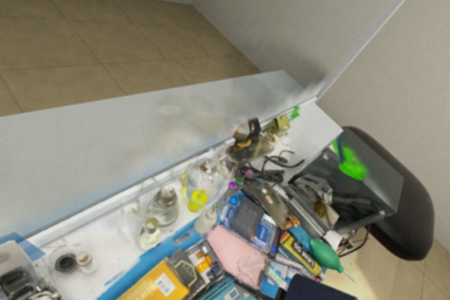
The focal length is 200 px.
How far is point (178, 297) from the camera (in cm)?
35.5
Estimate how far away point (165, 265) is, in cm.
37.5
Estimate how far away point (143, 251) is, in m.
0.402
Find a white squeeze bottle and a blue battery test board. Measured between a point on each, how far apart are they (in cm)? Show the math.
White squeeze bottle: pixel (201, 222), depth: about 42.2 cm
Blue battery test board: pixel (264, 238), depth: about 50.0 cm
Difference across the image: about 15.3 cm
Depth difference = 50.0 - 42.2 = 7.8 cm
Total distance = sqrt(difference across the image^2 + depth difference^2) = sqrt(15.3^2 + 7.8^2) = 17.2 cm
